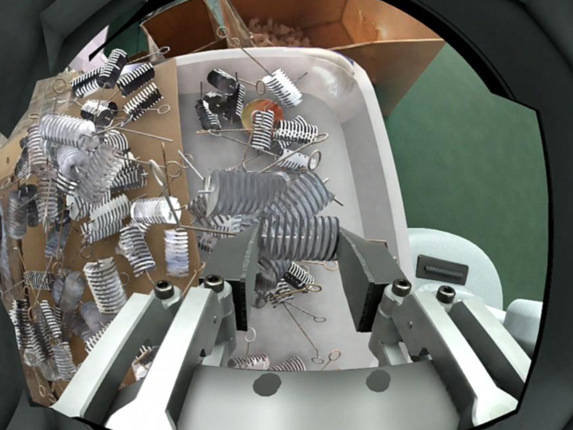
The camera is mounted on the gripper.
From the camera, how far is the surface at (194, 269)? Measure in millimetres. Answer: 222
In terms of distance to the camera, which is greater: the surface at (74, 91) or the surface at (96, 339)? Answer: surface at (74, 91)
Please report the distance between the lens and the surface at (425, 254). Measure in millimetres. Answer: 645
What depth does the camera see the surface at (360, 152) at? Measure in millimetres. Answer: 271
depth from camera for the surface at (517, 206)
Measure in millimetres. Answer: 953
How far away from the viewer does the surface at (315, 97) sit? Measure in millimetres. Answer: 292
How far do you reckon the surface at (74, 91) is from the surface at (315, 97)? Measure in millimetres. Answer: 262
